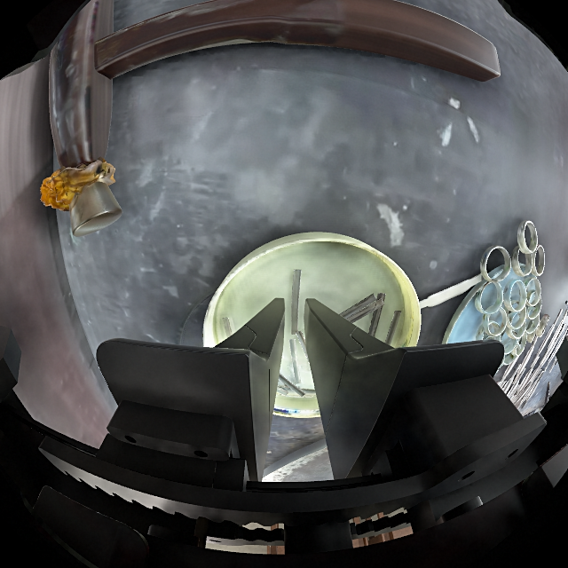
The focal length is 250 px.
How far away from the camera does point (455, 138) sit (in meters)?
0.09

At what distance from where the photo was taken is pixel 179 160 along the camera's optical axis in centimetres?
9.4

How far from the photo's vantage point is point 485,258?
109mm

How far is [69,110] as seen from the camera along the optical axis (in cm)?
5.4

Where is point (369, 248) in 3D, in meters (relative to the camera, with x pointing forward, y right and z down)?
(0.095, 0.034, -0.014)

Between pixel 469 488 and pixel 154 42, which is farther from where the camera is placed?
pixel 154 42

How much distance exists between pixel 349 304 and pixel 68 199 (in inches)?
5.24

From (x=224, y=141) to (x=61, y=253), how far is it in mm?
115

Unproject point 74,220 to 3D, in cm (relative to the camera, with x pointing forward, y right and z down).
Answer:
(7.1, -8.0, -2.4)

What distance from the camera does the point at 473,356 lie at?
37 millimetres

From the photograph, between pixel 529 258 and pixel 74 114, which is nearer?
pixel 74 114

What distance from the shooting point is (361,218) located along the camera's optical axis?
4.18 inches

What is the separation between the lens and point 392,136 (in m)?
0.09

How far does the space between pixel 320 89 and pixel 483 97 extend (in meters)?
0.09

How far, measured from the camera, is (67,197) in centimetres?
6.7

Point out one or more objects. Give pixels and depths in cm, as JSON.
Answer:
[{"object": "silver strip", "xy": [295, 328], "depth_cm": 12.5}, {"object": "silver ring", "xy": [533, 248], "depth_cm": 10.1}]

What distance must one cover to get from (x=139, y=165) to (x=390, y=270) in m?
0.13

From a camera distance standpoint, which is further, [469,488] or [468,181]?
[468,181]
